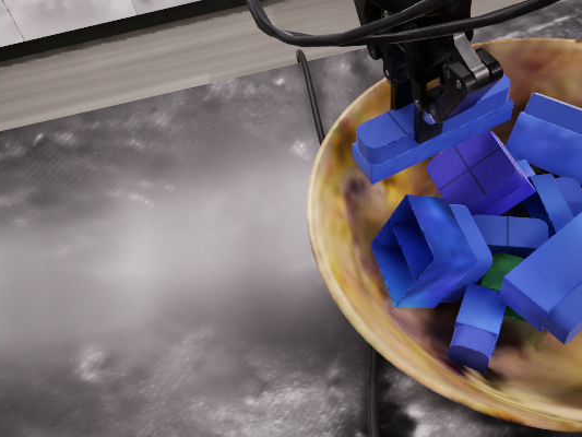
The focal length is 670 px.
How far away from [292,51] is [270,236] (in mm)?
1720

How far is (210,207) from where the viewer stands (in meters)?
0.64

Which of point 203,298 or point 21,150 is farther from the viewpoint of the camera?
point 21,150

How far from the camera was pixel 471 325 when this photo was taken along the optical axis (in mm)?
494

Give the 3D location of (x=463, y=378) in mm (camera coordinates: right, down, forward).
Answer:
(120, 111, 474)

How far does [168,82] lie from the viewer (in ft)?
7.30

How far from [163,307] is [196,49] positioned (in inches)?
73.17

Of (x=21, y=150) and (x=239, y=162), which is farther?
(x=21, y=150)

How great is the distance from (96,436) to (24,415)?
0.07 metres

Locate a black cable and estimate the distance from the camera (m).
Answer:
(372, 378), 0.515 m

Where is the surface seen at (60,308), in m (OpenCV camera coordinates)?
(-0.206, 0.080, 0.595)

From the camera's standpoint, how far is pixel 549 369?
1.650 feet

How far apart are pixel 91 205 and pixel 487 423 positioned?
0.41 meters

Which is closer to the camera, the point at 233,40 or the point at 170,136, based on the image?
the point at 170,136

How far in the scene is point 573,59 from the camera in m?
0.59

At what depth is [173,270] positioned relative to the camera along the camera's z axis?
0.60 meters

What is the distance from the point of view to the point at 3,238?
25.65 inches

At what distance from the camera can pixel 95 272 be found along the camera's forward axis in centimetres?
61.4
